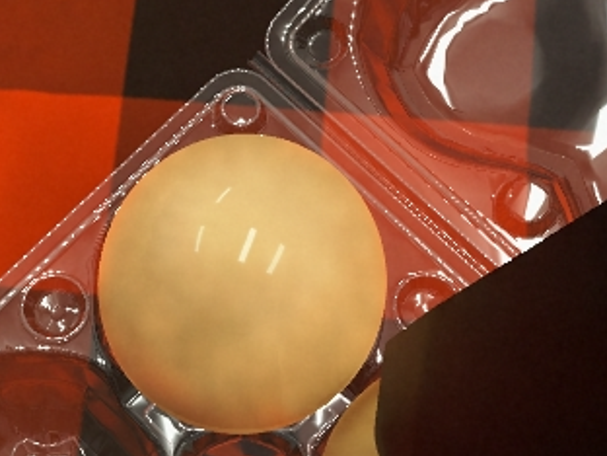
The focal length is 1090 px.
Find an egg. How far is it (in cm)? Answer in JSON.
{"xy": [259, 223], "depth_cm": 14.1}
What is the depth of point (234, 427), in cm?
16.6
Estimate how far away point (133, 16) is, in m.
0.22
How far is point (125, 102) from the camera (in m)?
0.22
